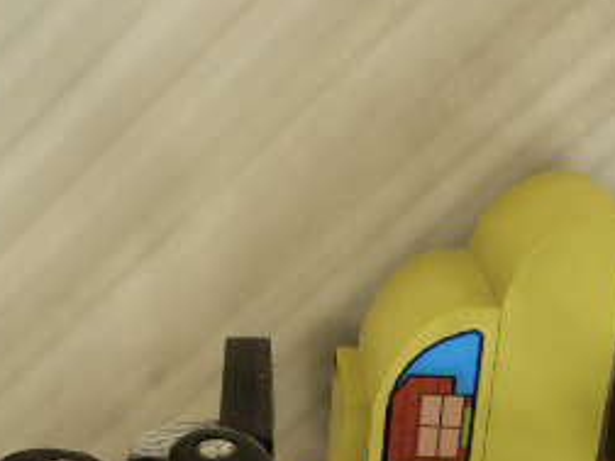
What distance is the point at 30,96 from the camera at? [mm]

178 millimeters

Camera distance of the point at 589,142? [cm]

18.2 centimeters

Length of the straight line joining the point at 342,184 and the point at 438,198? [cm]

1.8 centimeters

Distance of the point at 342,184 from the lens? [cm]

18.3 centimeters

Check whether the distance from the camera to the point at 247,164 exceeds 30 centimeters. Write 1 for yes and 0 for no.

0

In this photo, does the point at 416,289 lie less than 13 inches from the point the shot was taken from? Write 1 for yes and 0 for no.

1

